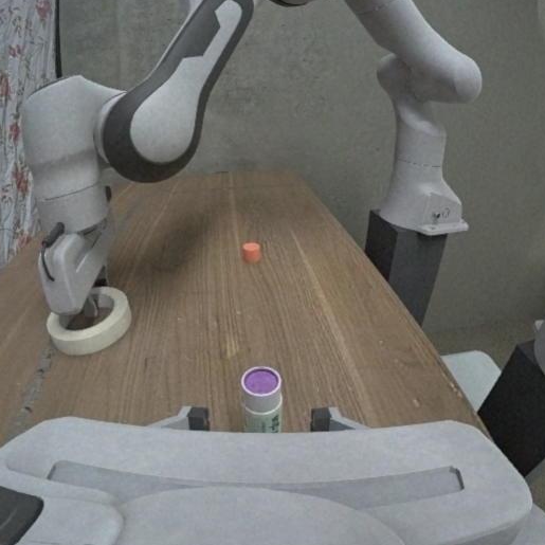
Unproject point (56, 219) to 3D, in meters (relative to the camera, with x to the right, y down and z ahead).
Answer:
(-0.241, -0.064, 0.312)

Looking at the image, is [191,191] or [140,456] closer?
[140,456]

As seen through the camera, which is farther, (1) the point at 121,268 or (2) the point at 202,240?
(2) the point at 202,240

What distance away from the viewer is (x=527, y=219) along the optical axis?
136.7 cm

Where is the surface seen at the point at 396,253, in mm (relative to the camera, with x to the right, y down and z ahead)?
(268, -44, 681)

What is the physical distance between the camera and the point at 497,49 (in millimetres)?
928

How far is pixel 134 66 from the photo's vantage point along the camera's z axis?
873mm

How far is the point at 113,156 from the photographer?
0.880 ft

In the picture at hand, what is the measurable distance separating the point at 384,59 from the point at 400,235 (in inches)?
15.70

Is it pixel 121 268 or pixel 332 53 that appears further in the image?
pixel 332 53

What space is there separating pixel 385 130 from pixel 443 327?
1.139 meters

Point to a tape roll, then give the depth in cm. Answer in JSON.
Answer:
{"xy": [58, 332], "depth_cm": 33.3}

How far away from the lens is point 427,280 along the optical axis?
0.737 metres

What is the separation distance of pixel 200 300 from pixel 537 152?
170.3cm

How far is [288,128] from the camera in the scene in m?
1.061

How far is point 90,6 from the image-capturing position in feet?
2.385

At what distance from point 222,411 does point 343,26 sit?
3.859 feet

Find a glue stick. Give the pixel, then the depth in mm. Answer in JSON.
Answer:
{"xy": [257, 405], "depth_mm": 188}

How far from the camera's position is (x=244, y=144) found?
1.070m
